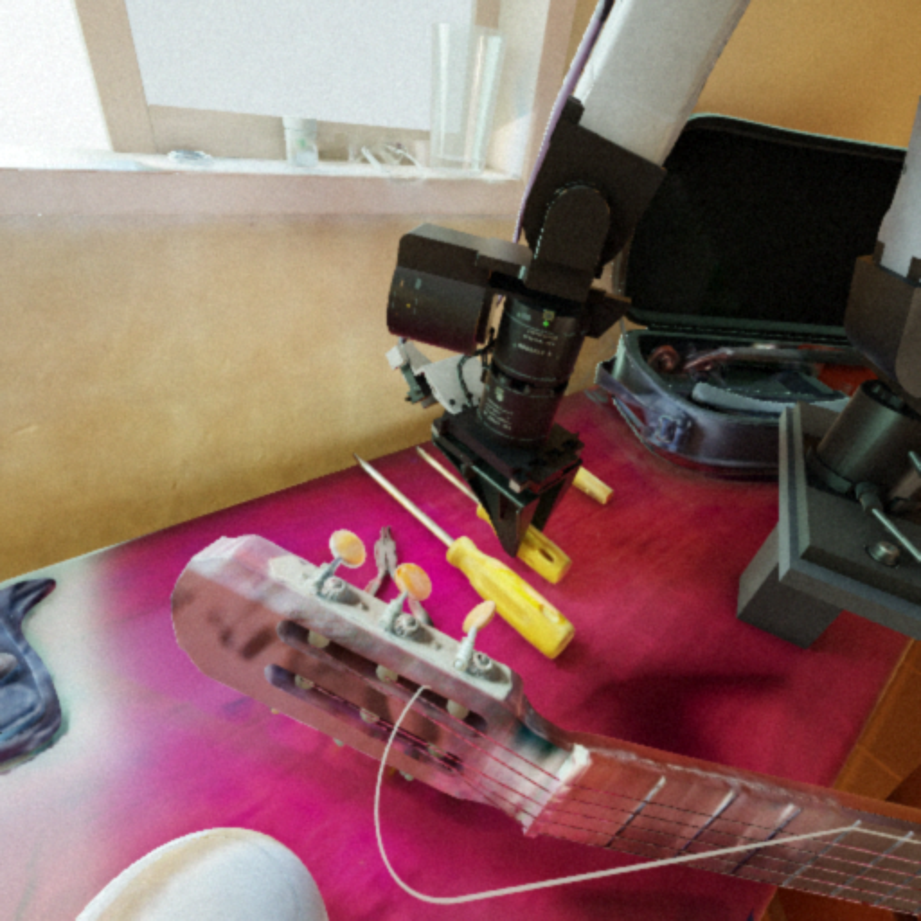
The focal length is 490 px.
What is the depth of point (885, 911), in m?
0.392
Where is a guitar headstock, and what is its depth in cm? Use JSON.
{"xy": [357, 643], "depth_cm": 20.5}
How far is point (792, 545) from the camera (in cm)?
28.2
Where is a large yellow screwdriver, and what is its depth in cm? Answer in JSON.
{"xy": [482, 567], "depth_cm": 37.6}
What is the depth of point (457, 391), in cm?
39.5
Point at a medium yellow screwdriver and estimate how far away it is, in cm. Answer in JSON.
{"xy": [540, 558], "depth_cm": 38.9}
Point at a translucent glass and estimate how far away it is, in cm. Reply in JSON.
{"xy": [464, 85], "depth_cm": 44.3}
